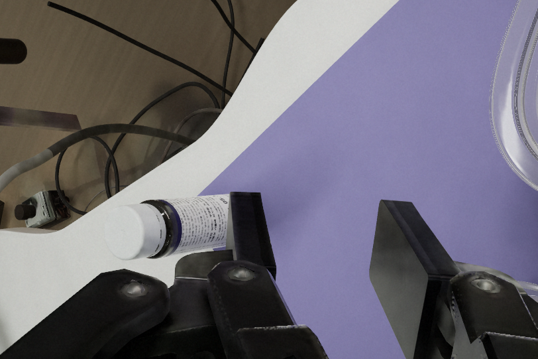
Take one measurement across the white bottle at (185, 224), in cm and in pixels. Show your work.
True size ~ 2.3 cm
Opposite edges: (184, 197), (188, 252)
Apparent size = sqrt((188 - 184)**2 + (252 - 197)**2) = 55 px
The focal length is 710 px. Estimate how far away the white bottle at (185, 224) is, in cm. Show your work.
Depth = focal length * true size / apparent size = 710 * 2.3 / 55 = 29.7 cm
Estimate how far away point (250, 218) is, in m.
0.152
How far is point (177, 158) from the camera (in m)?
0.356
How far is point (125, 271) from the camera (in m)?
0.123
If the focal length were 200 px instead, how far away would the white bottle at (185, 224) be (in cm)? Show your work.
Depth = focal length * true size / apparent size = 200 * 2.3 / 55 = 8.4 cm
